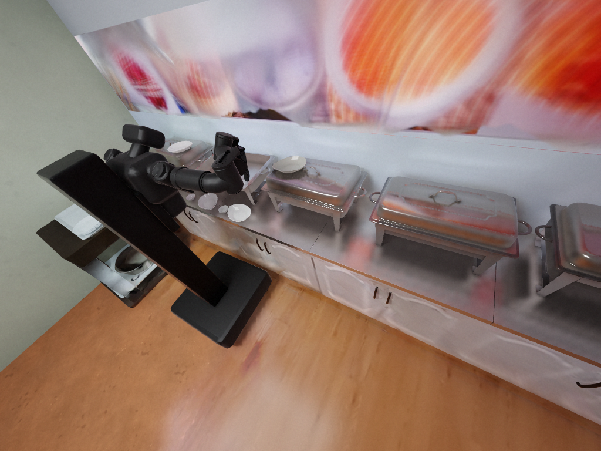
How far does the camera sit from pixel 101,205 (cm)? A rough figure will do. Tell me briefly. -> Roughly 85 cm from the viewpoint.
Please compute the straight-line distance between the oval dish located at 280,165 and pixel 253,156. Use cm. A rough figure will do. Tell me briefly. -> About 40 cm.
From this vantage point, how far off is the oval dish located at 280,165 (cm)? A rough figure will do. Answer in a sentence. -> It's roughly 127 cm from the lens.
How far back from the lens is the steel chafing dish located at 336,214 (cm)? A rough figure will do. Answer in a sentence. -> Its depth is about 111 cm.
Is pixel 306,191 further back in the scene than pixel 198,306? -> no
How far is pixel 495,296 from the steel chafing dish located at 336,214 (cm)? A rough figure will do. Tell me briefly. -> Just about 73 cm.
